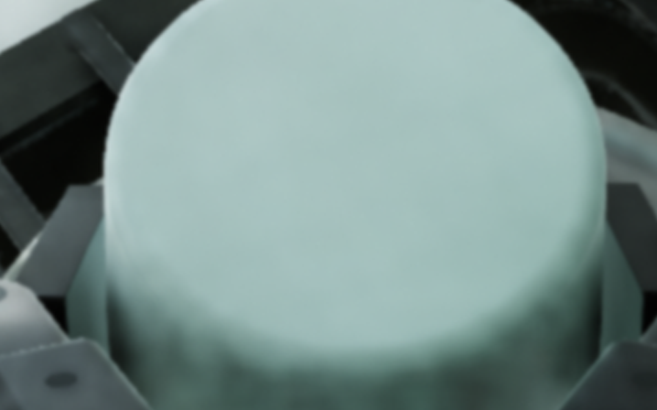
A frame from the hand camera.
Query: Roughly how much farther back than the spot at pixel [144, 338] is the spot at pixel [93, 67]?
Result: My estimate is 278 millimetres.
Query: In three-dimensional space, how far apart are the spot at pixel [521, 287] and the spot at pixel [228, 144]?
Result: Just about 35 millimetres.
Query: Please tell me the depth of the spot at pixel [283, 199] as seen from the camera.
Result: Depth: 150 millimetres.
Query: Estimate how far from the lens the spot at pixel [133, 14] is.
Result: Approximately 447 millimetres.
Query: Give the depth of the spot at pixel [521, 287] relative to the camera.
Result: Its depth is about 145 millimetres.
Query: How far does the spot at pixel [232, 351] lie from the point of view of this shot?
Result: 144 millimetres or so.
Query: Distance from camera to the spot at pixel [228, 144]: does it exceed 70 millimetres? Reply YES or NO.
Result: YES
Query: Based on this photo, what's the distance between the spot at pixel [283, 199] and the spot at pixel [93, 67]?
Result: Around 296 millimetres, point to point.
